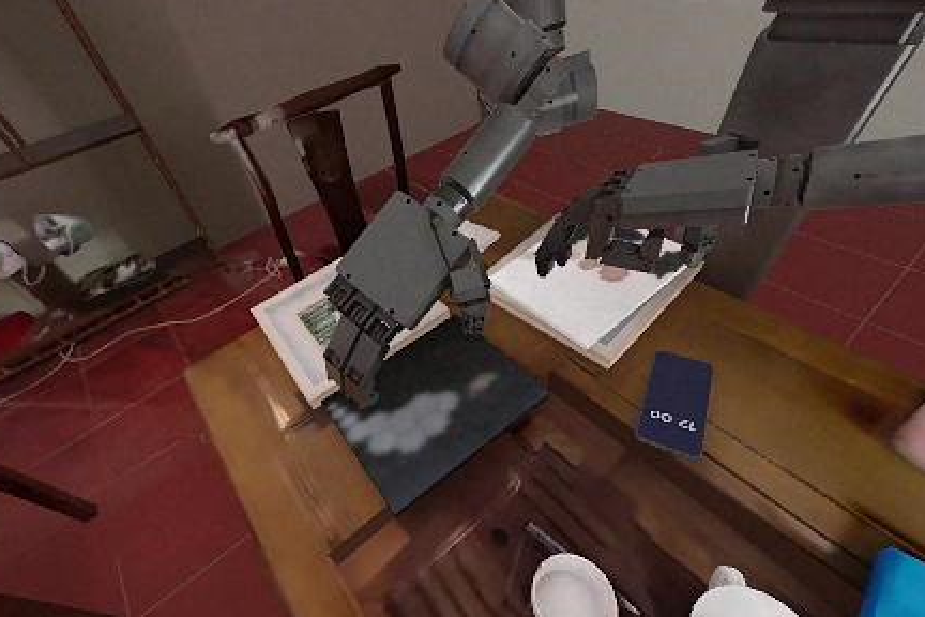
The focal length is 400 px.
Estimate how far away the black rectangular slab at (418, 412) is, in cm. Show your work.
True size ~ 25.3 cm
Opposite edges: (358, 460), (498, 349)
Size in the image = sqrt((498 - 358)**2 + (460 - 349)**2) = 179 px
Depth = focal length * true size / size in the image = 400 * 25.3 / 179 = 56.5 cm
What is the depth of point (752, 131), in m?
0.52
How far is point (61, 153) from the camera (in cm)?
146.9
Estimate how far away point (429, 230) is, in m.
0.38
